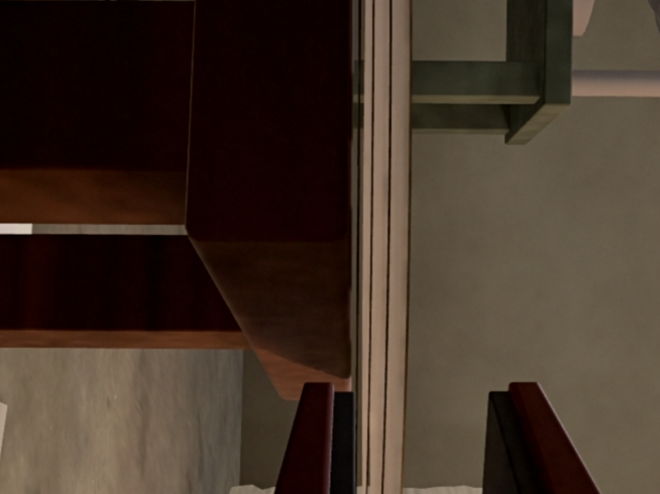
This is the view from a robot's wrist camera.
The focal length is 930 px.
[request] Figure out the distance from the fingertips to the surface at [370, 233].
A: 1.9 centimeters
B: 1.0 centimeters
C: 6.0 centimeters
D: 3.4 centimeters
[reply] C
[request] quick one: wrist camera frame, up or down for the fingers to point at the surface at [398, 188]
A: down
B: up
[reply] B
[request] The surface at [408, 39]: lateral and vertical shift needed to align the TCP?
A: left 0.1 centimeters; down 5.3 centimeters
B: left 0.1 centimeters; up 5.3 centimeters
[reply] B
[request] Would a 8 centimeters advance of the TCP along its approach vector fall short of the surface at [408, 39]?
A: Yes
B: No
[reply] B
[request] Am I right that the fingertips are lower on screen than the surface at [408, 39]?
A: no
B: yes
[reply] B
